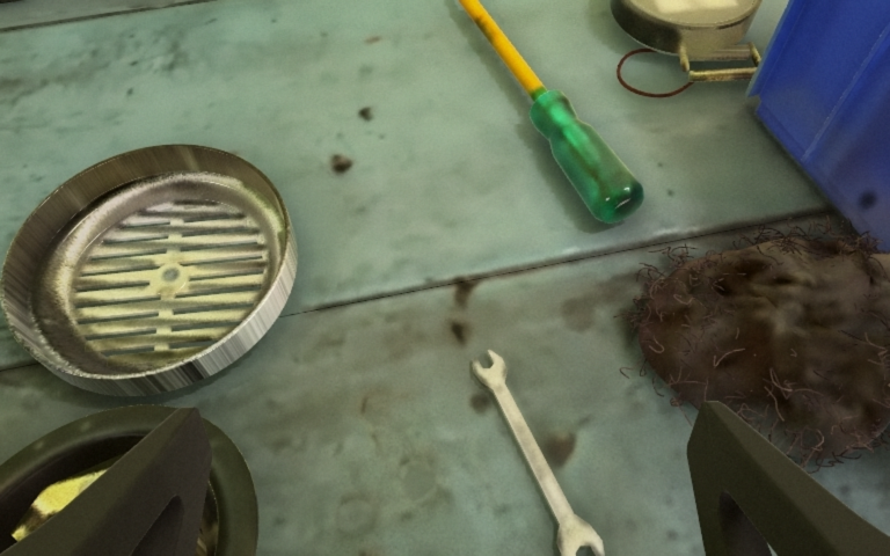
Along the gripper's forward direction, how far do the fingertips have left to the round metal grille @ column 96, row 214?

Along where the gripper points, the separation between its tips and the round metal grille is 18.3 centimeters.

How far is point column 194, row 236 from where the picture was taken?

The range from the camera to point column 194, row 236 is 31.0 centimeters.

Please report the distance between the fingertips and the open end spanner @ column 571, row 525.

The open end spanner lies roughly 14.0 centimeters from the fingertips.

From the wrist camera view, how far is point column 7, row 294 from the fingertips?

From the end effector fingertips to point column 7, row 294 it is 22.9 centimeters.

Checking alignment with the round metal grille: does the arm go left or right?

With respect to the fingers, the round metal grille is located on the left.

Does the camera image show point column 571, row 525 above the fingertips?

No.

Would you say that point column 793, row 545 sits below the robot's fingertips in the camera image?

Yes.

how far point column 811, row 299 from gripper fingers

The straight-line distance between the gripper tips and point column 811, row 299 is 19.2 centimeters.

